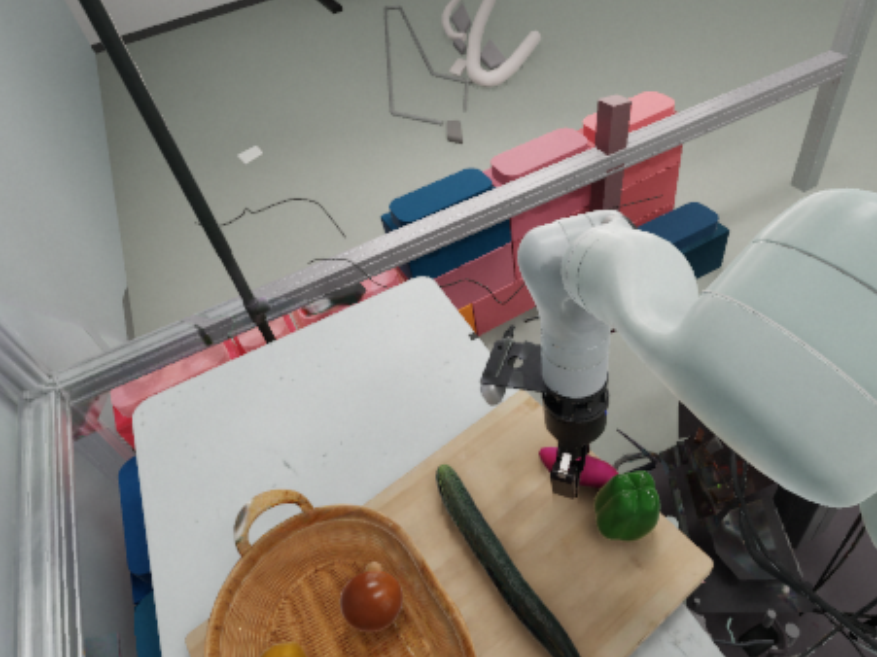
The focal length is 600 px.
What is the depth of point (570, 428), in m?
0.677
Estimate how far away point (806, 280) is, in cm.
21.0
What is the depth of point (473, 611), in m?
0.726
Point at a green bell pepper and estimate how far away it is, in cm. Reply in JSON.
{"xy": [634, 494], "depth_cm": 71.5}
